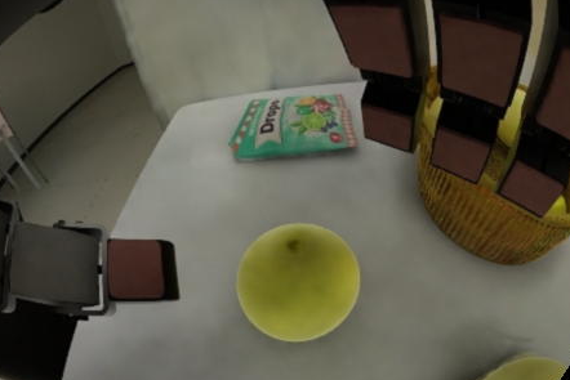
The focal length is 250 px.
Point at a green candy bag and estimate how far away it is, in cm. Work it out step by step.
Location: (254, 138)
Endpoints: (235, 130), (351, 119)
Size in pixels = sqrt((351 - 235)^2 + (130 - 119)^2) = 117 px
Actual size: about 15.0 cm
Distance from the camera = focal length * actual size / size in pixels = 250 * 15.0 / 117 = 32.1 cm
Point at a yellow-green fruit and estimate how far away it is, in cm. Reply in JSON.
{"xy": [276, 287], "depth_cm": 10.8}
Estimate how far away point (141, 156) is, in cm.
181.1
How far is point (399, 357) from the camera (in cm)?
11.6
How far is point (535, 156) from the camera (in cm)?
5.0
